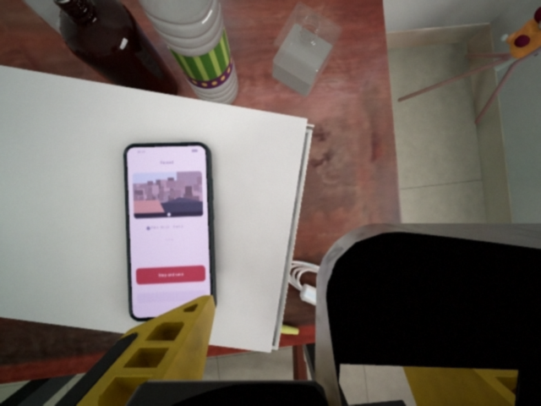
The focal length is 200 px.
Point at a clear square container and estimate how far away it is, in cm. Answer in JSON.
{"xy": [308, 35], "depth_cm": 24.0}
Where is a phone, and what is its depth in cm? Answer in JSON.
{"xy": [180, 259], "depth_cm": 17.7}
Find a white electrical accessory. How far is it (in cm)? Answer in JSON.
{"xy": [308, 292], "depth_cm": 29.4}
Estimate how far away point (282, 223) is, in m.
0.19
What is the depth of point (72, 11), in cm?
17.6
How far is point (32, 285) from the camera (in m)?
0.18
